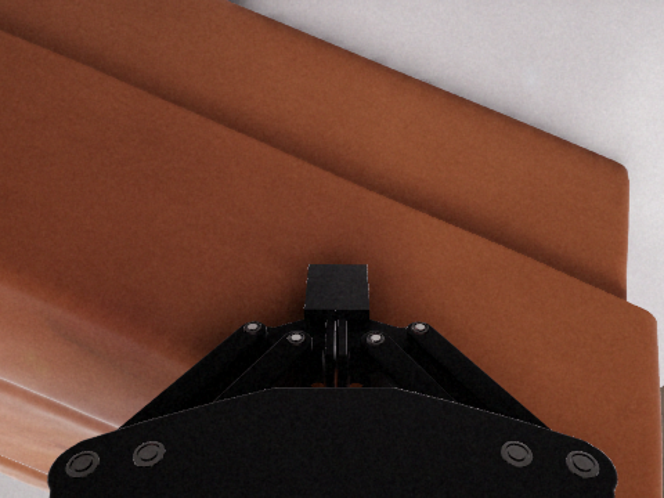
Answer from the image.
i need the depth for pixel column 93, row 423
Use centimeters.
about 22.5 centimeters

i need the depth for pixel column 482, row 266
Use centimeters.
about 17.1 centimeters

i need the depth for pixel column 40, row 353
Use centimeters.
about 16.7 centimeters

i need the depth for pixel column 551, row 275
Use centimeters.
about 17.6 centimeters

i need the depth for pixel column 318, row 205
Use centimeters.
about 17.0 centimeters

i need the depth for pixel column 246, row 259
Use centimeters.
about 15.4 centimeters

